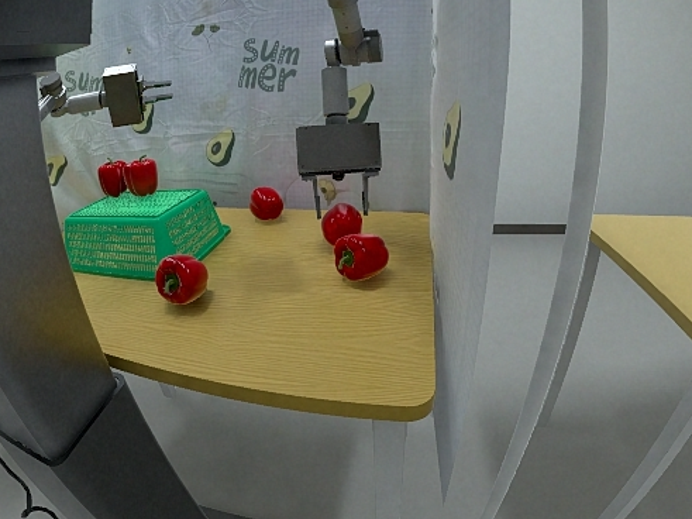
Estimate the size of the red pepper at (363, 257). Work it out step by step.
True size ≈ 8.3 cm
Endpoints: (335, 257), (388, 257)
Size in the image = 388 - 335 = 53 px
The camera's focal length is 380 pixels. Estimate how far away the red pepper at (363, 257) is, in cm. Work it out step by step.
Depth = focal length * true size / size in the image = 380 * 8.3 / 53 = 59.5 cm
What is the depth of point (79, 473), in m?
0.252
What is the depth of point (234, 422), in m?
1.139
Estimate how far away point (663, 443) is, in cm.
46.9
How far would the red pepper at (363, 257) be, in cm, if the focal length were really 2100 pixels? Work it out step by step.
Depth = focal length * true size / size in the image = 2100 * 8.3 / 53 = 328.9 cm
